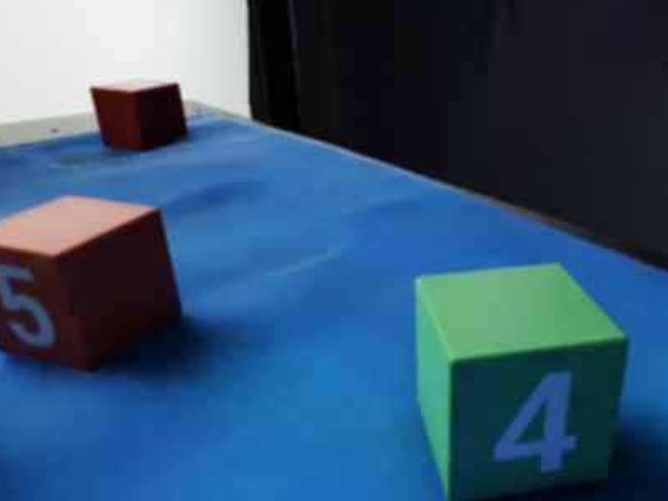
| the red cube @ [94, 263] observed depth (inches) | 5.7 |
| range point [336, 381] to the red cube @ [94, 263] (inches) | 2.3 |
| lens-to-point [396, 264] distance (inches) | 7.4 |
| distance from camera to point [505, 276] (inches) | 4.4 |
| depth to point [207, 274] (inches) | 7.6 |
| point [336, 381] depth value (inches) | 5.5 |
